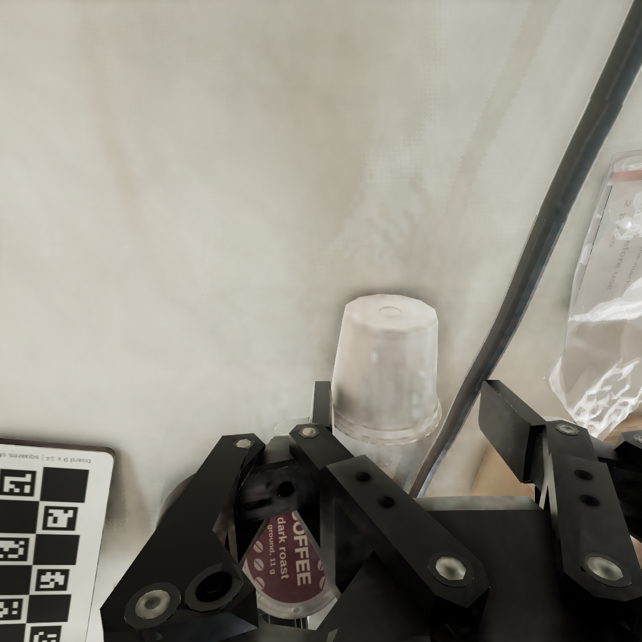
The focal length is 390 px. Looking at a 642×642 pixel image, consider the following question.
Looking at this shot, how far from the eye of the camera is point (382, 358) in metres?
0.141

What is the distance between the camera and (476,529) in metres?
0.084

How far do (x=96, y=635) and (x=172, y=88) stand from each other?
16.36 inches

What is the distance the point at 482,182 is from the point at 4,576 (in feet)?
0.964

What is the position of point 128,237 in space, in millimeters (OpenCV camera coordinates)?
(-69, -30, 141)

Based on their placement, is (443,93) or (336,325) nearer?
(443,93)

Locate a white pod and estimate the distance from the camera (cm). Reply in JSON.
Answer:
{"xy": [401, 339], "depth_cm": 13.8}

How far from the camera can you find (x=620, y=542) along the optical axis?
0.233 feet

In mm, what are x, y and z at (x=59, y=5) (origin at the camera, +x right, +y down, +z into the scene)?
(-69, -83, 104)

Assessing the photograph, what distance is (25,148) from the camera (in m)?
0.121

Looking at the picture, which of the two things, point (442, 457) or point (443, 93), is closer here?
point (443, 93)

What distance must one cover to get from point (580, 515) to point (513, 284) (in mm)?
81

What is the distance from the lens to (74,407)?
0.183 m

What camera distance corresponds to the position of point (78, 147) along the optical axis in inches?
4.85

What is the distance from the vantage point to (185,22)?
4.31 inches

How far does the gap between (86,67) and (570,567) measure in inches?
6.45

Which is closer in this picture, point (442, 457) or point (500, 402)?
point (500, 402)

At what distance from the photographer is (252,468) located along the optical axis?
10.8cm
